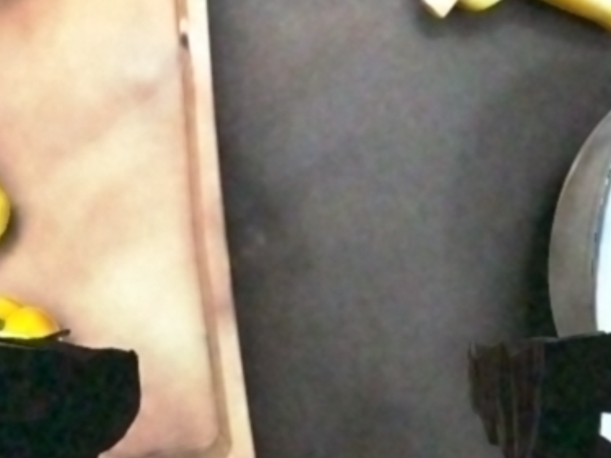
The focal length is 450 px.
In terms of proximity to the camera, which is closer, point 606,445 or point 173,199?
point 606,445

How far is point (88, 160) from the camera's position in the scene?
14.1 cm

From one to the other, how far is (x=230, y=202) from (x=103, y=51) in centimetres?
7.2

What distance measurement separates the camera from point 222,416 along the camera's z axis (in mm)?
141

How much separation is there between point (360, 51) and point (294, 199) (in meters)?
0.06

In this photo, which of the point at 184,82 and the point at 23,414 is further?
the point at 184,82

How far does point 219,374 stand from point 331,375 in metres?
0.04

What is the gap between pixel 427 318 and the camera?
14.9cm

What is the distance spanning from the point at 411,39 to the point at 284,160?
2.44 inches

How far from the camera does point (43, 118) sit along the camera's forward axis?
0.14 meters

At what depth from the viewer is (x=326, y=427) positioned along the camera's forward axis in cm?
15.0

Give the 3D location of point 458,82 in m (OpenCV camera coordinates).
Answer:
(0.054, -0.051, 0.146)

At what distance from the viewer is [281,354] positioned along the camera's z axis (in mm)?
149

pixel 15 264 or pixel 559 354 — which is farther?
pixel 15 264

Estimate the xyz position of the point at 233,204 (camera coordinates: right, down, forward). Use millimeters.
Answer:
(-23, -8, 146)

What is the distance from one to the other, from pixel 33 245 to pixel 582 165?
18.3cm

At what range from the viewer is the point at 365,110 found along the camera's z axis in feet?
0.48

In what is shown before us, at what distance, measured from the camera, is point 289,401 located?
0.15m

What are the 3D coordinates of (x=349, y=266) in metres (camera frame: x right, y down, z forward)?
(0.014, 0.012, 0.148)

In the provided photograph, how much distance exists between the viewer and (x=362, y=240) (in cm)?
14.8

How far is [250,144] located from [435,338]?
0.300 ft
